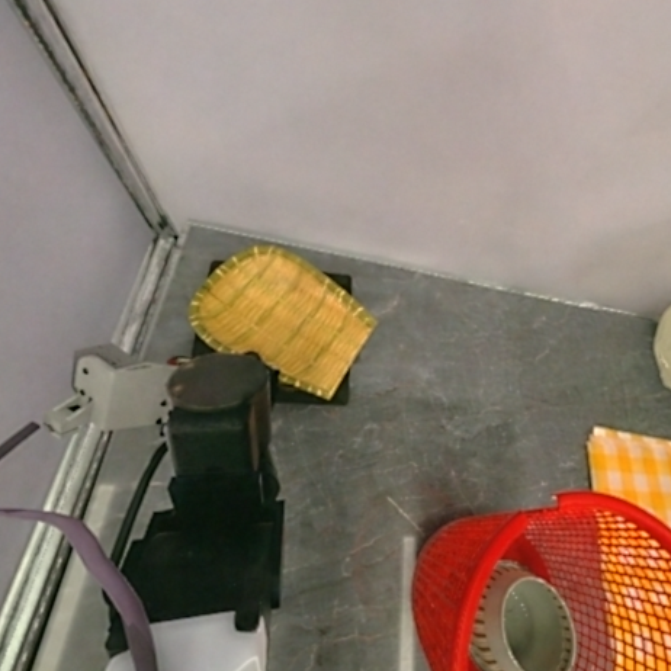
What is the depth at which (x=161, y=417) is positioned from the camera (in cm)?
32.1

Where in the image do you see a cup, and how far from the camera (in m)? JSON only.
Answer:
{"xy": [519, 620], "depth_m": 0.343}

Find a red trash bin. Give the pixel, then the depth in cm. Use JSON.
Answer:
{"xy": [458, 558], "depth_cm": 28.0}

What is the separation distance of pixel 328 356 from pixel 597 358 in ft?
1.62

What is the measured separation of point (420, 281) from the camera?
57.8 centimetres

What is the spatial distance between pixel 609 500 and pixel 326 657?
34.9 centimetres

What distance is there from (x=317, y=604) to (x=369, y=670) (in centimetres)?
9.2

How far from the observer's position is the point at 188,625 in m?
0.16

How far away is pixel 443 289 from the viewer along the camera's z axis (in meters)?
0.57

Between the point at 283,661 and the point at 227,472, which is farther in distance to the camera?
the point at 283,661

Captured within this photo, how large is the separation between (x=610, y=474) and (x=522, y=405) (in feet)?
0.56

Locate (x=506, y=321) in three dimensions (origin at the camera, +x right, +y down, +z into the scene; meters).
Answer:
(0.313, -0.020, 0.558)

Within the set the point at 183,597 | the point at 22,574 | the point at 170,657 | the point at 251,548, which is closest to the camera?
the point at 170,657

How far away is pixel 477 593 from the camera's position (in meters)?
0.21

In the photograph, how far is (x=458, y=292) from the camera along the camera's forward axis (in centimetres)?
57.5

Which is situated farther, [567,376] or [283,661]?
[567,376]

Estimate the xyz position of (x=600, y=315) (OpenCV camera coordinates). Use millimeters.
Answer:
(523, -34, 581)

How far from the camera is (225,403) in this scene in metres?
0.20

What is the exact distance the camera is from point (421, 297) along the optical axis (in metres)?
0.56

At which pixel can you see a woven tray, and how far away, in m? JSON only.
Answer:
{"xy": [317, 317], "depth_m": 0.483}
